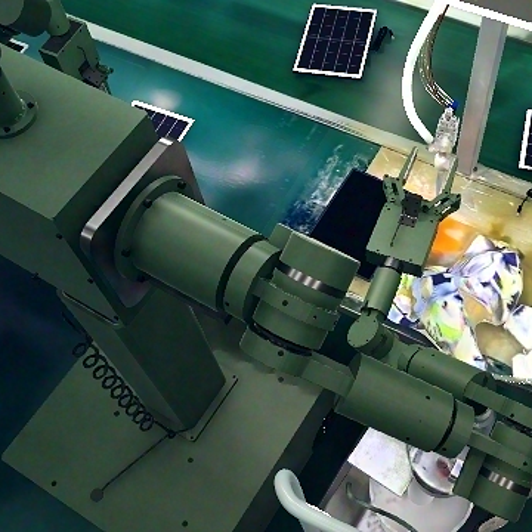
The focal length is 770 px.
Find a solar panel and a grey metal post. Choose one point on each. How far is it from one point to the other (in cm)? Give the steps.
Solar panel: at (345, 39), depth ≈ 171.0 cm
Grey metal post: at (483, 68), depth ≈ 126.6 cm
Offset across the image ≈ 28.3 cm
Depth offset = 171.0 - 126.6 = 44.4 cm
Total distance = √(offset across the image² + depth offset²) = √(28.3² + 44.4²) = 52.7 cm
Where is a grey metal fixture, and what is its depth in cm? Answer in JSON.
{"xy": [441, 163], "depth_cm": 136.5}
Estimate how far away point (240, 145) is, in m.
1.590
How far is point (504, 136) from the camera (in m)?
1.569
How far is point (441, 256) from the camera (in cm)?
143.0
